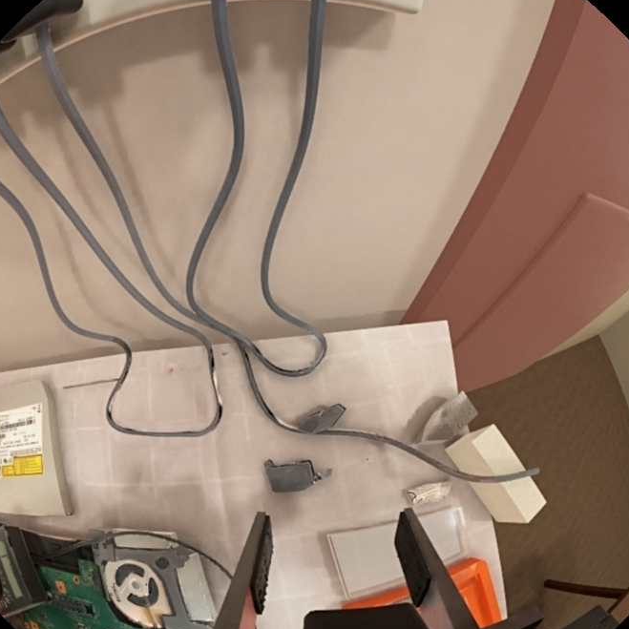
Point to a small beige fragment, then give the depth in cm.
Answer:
(426, 493), 17.9 cm

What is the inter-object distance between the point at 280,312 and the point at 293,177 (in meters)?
0.10

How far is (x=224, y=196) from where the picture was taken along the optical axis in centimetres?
13.3

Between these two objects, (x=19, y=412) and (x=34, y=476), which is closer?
(x=34, y=476)

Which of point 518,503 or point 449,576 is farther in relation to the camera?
point 518,503

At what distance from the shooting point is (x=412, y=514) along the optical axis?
4.19 inches

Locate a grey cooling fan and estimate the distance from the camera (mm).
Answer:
(149, 592), 111 mm

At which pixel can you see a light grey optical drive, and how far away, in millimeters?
[26,446], 150 millimeters

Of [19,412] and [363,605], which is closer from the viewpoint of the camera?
[363,605]

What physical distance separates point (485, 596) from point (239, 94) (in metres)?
0.34

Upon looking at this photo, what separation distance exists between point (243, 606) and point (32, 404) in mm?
263

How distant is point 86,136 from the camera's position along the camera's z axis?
7.5cm

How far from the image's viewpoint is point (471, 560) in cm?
14.5

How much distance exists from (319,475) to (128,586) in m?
0.17

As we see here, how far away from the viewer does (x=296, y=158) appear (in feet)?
0.41

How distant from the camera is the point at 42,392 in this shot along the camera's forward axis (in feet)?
0.59

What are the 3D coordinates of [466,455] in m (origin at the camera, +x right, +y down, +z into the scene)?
(0.113, 0.104, 0.180)

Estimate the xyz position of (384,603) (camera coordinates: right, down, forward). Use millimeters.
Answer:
(47, 194, 125)

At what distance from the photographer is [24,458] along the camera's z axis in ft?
0.47

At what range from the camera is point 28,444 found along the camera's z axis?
0.15 metres
